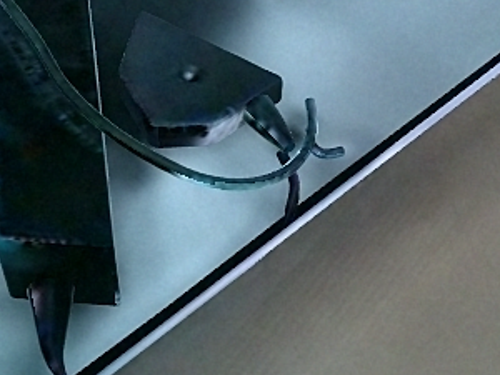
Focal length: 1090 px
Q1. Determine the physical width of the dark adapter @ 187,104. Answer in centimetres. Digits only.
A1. 7.9

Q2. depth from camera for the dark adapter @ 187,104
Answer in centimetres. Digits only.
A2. 61.2

